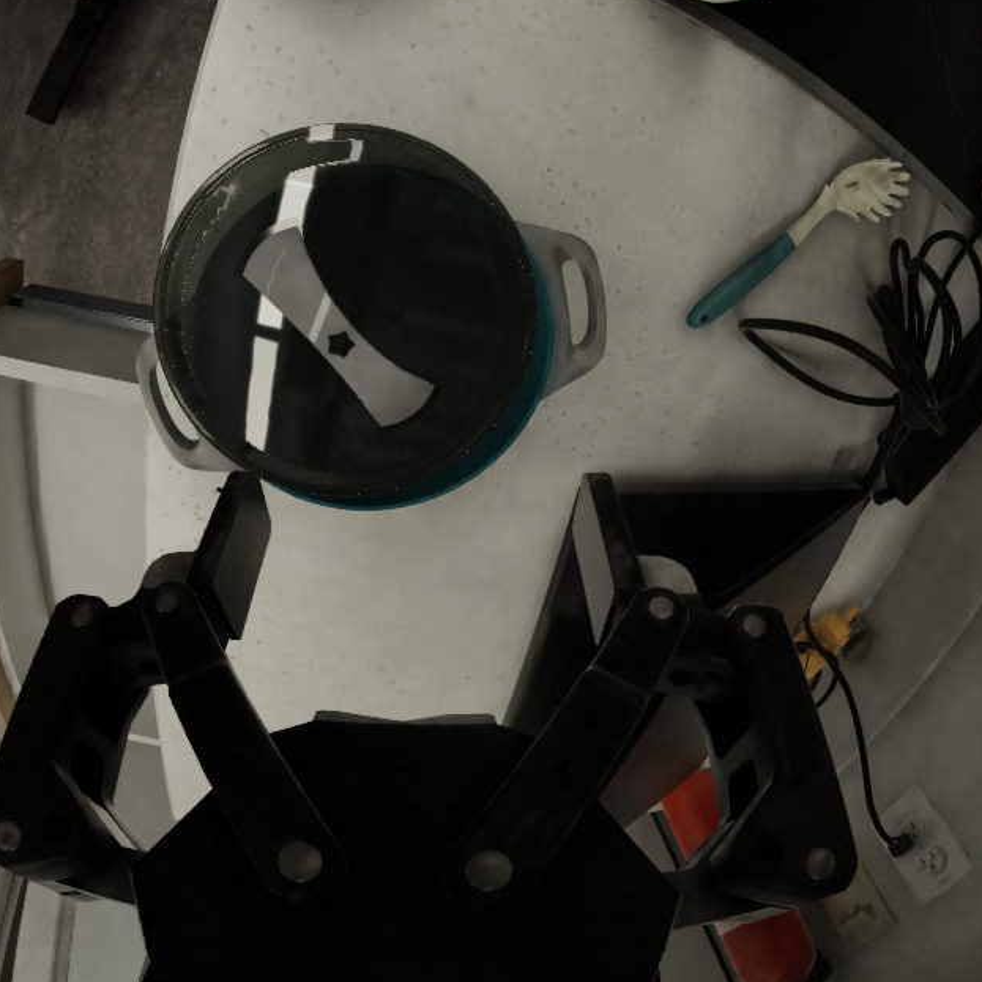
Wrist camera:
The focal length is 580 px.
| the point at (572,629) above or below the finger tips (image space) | below |
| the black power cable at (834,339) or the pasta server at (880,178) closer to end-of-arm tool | the black power cable |
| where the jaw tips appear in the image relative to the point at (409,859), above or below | above |
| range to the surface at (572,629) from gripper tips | 23.9 cm |
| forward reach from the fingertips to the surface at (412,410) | 2.1 cm |
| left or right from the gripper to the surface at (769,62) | right |
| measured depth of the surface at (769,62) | 21.7 cm |
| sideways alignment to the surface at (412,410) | left by 0.3 cm |
